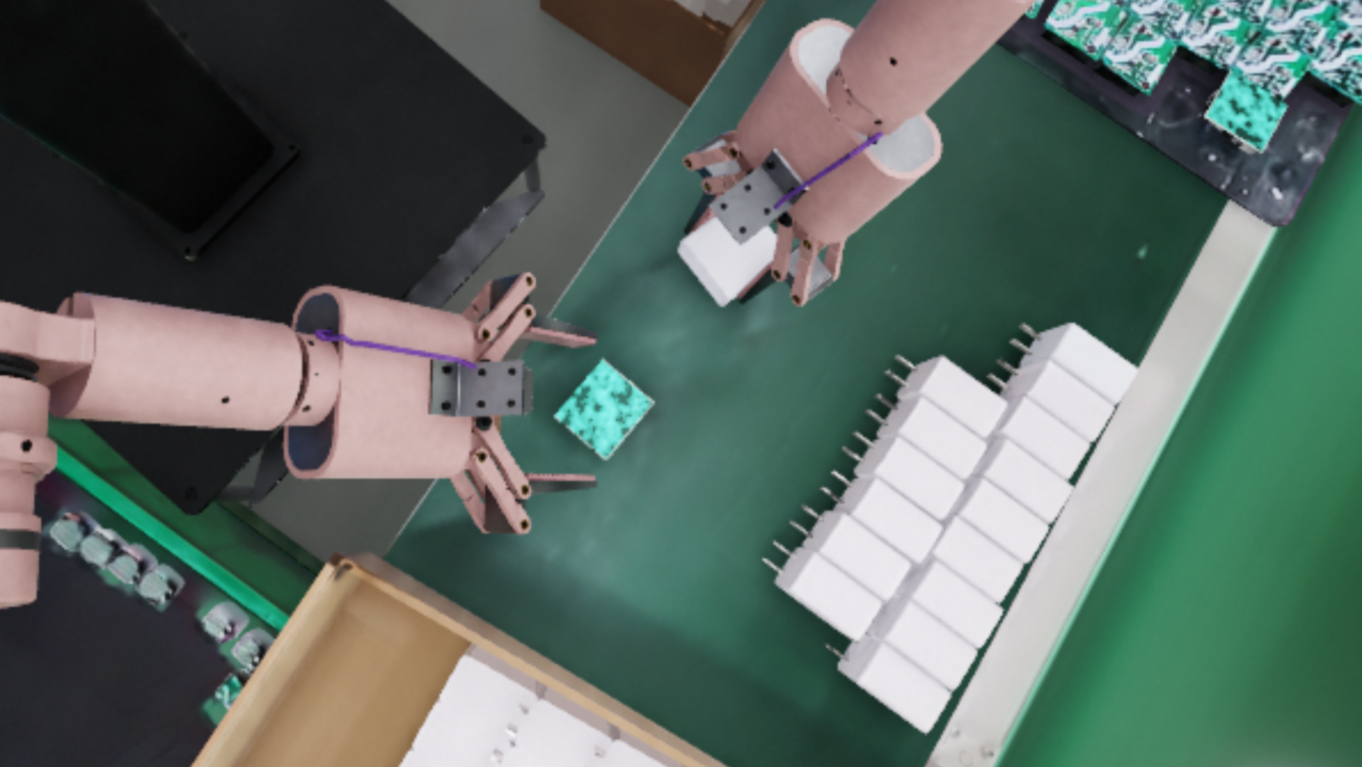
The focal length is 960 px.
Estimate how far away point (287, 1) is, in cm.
112.3
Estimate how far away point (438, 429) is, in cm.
47.5
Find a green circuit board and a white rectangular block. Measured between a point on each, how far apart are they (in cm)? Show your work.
Green circuit board: pixel (603, 417), depth ≈ 60.4 cm
White rectangular block: pixel (1040, 502), depth ≈ 59.1 cm
Gap in the image plane ≈ 27.4 cm
Depth gap = 60.4 − 59.1 = 1.3 cm
Total distance = √(gap in the image plane² + depth gap²) = √(27.4² + 1.3²) = 27.4 cm
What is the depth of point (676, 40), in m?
1.308
